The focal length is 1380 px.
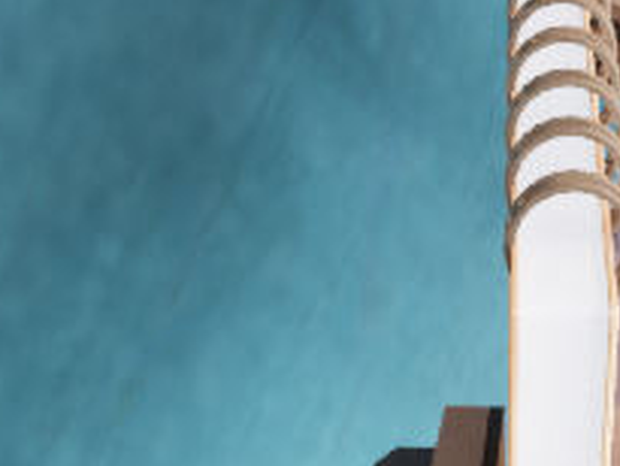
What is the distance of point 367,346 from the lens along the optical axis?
0.430 meters

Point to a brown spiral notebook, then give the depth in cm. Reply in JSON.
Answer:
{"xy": [558, 104], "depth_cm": 14.3}

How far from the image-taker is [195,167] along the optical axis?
33.7cm

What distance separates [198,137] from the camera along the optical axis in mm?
335

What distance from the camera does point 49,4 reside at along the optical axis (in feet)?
0.934

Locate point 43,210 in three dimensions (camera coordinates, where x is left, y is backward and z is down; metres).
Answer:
(0.054, -0.298, -0.005)

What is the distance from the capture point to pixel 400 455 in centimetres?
15.2

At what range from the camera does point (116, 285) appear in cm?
32.3

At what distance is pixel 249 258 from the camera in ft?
1.198

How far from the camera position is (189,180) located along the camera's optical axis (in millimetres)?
336

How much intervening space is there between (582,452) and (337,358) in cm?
29.4

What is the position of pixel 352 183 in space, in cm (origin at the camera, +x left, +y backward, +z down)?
(-1.2, -40.0, -1.4)
